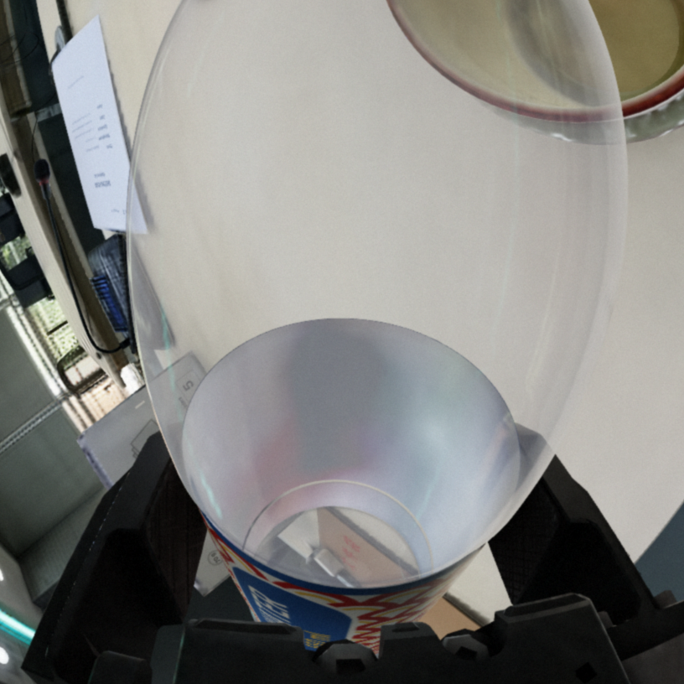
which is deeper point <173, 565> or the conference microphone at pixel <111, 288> The conference microphone at pixel <111, 288> sits farther back.
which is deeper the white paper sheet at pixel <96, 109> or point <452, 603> Point <452, 603> sits farther back.
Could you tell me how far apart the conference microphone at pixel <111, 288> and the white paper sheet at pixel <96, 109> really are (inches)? The distance is about 11.8 in.
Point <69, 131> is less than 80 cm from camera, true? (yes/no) Yes.
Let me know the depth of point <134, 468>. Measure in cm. Depth: 6.3 cm.
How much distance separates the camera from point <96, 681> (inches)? Close to 0.9 in.
